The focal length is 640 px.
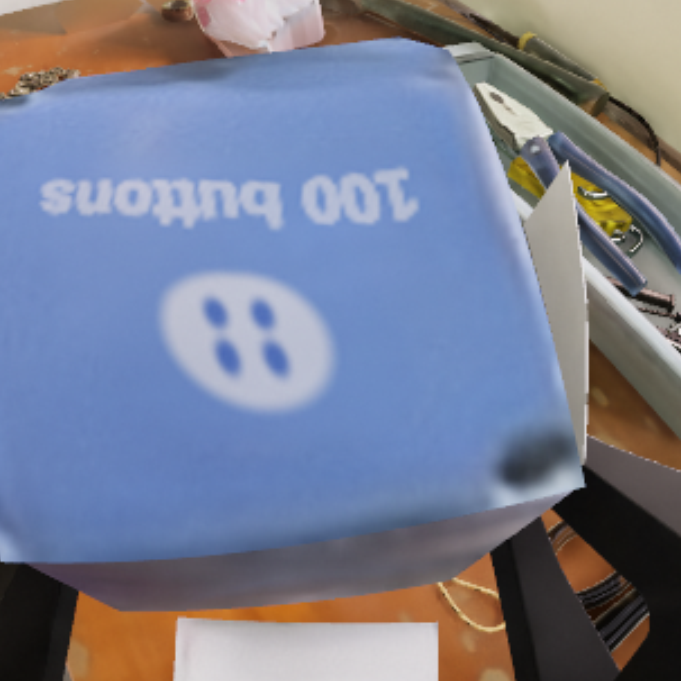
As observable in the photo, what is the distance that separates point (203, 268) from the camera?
7.5 centimetres

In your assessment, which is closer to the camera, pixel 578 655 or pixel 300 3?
pixel 578 655

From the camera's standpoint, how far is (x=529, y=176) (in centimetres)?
38.7

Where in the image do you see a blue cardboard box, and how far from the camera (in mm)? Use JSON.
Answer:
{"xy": [149, 416], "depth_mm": 70}

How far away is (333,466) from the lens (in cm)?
7.1

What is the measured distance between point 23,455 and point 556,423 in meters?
0.062

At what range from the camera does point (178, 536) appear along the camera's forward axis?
0.223 ft

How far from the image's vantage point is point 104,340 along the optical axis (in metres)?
0.071

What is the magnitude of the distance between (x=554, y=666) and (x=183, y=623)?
11.1cm

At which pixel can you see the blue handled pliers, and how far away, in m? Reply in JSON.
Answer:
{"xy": [513, 120], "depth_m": 0.391}

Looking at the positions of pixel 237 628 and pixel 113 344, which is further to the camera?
pixel 237 628

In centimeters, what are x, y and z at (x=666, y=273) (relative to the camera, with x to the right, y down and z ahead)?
(20.8, -3.4, 37.0)

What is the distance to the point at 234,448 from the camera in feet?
0.231

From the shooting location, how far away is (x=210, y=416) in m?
0.071

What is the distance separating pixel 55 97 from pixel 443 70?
59mm

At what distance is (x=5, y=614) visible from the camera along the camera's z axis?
0.085 meters

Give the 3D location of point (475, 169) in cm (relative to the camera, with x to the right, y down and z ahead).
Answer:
(1.8, -2.2, 7.9)

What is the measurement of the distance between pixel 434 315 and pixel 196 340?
2.8 cm
